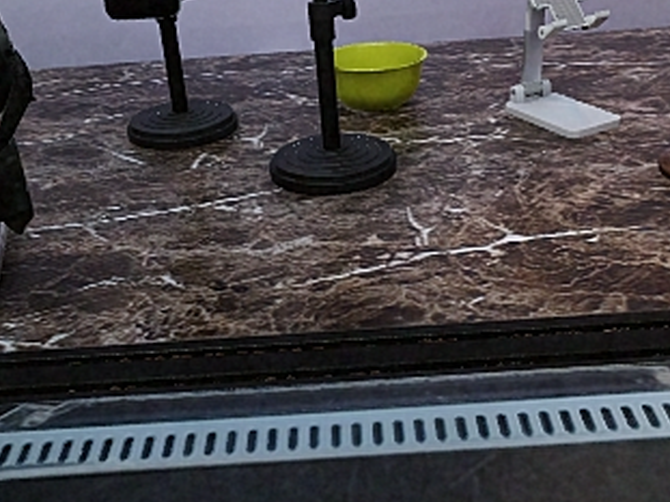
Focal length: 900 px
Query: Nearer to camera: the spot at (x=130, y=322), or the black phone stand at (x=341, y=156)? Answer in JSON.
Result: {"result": "spot at (x=130, y=322)"}
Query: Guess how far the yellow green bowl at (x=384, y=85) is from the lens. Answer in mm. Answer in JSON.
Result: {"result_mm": 925}
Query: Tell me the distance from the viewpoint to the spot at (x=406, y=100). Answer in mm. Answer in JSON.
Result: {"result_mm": 957}
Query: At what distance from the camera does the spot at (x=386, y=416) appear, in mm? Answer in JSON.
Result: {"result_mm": 485}
